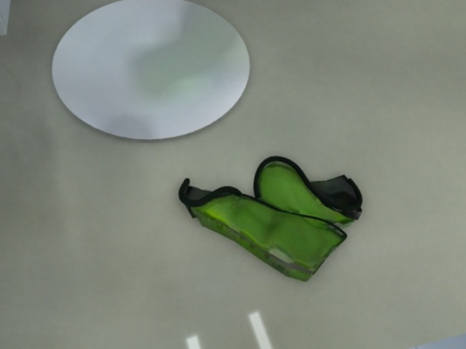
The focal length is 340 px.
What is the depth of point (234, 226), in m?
0.373
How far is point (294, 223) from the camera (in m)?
0.382
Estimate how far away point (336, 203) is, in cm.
39.9
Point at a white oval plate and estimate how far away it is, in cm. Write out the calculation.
Position in the image: (162, 52)
Edges: (52, 69), (249, 69)
Apparent size = 249 − 52 = 197 px
Real size ≈ 27.3 cm
Depth = focal length × real size / apparent size = 340 × 27.3 / 197 = 47.1 cm
